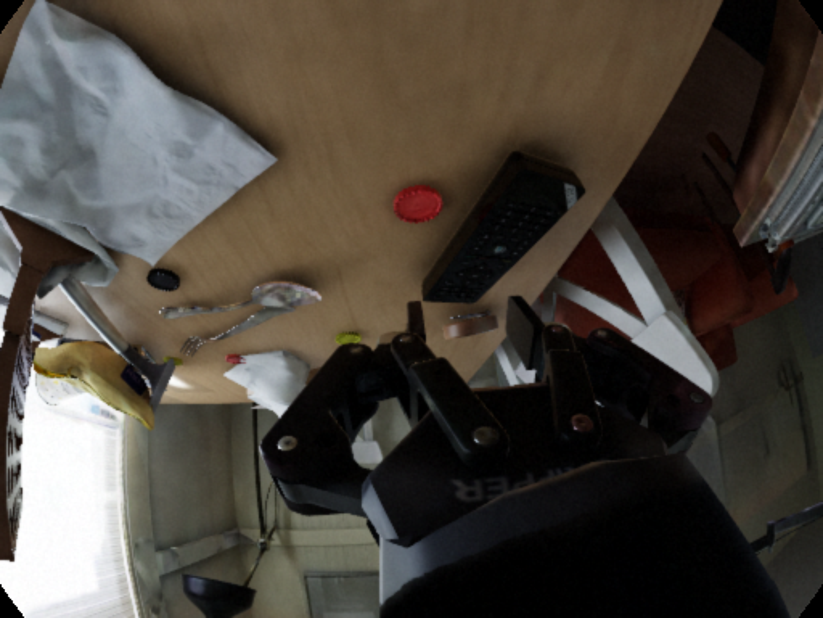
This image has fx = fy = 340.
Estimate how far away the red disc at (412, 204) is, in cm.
22.7
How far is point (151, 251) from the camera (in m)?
0.212
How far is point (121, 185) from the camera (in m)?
0.147
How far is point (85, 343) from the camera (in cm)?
30.1
